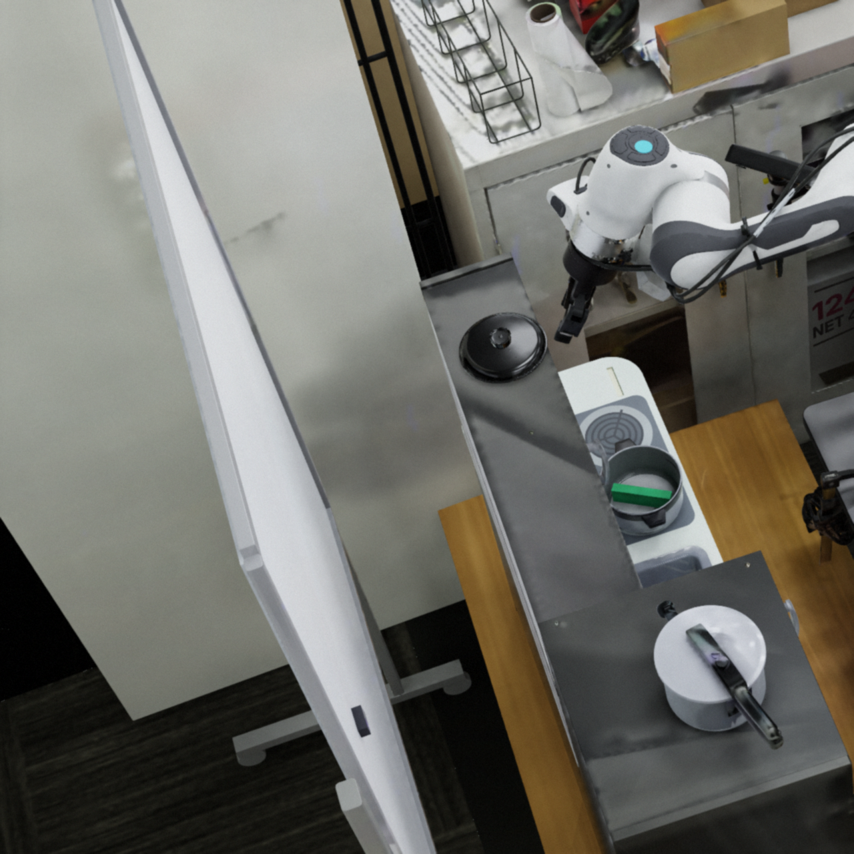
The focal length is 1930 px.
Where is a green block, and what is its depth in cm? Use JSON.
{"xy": [659, 498], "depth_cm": 287.7}
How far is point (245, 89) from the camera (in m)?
2.740
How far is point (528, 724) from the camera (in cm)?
332.5
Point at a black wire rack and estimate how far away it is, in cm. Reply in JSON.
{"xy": [465, 69], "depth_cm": 309.0}
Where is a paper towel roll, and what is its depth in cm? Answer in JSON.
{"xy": [559, 63], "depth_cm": 303.9}
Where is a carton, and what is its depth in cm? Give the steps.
Position in the image: (752, 37)
Opposite edges: (659, 61), (787, 17)
Size in the image = sqrt((787 - 659)**2 + (61 - 17)**2) = 135 px
True size ~ 21.1 cm
Distance = focal length * true size / size in the image = 1930 * 21.1 / 135 = 301.7 cm
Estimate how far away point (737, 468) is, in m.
3.551
